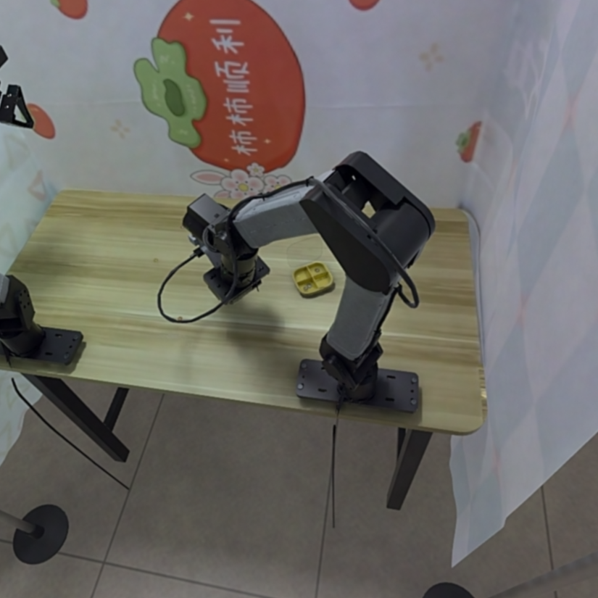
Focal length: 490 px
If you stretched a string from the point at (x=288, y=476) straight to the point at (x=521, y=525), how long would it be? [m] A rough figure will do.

0.7

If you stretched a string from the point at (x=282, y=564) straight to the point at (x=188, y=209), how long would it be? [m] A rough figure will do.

1.1

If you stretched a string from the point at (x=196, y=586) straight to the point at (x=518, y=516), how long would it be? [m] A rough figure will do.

0.9

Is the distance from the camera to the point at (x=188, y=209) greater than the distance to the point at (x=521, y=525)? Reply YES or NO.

NO

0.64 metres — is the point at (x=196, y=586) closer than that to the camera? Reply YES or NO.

NO

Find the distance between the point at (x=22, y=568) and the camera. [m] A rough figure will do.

1.4

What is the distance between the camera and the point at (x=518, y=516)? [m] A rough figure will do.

1.4

